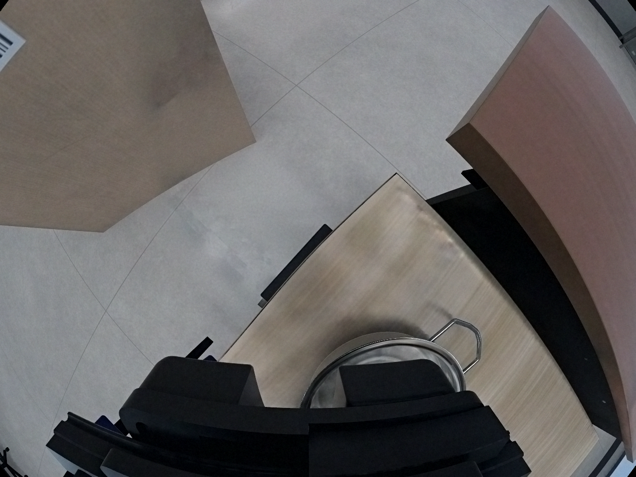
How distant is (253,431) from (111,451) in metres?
0.021

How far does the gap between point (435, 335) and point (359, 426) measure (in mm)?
121

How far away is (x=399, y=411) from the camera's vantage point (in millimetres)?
32

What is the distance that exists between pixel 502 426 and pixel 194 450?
4.8 cm

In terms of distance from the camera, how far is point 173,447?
30 millimetres

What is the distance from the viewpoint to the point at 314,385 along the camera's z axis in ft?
0.410

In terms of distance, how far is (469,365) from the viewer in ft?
0.435

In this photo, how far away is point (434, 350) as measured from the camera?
0.417 ft

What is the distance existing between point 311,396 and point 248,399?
0.101 metres

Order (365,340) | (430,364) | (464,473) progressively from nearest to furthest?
1. (464,473)
2. (430,364)
3. (365,340)

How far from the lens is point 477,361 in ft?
0.431

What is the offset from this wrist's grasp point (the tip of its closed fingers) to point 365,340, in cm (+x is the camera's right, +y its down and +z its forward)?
(3.4, -4.2, 1.2)

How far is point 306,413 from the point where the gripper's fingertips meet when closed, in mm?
124

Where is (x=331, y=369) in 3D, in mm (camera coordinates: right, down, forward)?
(7, 66, 126)

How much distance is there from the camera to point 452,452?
0.024 metres

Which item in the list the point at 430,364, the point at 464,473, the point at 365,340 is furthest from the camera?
the point at 365,340

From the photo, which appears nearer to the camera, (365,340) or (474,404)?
(474,404)

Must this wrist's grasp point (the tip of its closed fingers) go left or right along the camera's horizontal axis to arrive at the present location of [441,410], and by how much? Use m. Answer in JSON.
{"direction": "right", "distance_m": 0.026}

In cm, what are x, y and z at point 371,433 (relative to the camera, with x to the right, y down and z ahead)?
(0.7, 2.7, 3.0)

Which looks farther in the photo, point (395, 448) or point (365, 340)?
point (365, 340)

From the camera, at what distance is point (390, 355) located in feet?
0.512

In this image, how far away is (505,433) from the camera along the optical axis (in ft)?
0.082

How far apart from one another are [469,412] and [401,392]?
0.012 meters

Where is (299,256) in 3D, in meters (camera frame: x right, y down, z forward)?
(-0.036, 0.035, 0.540)
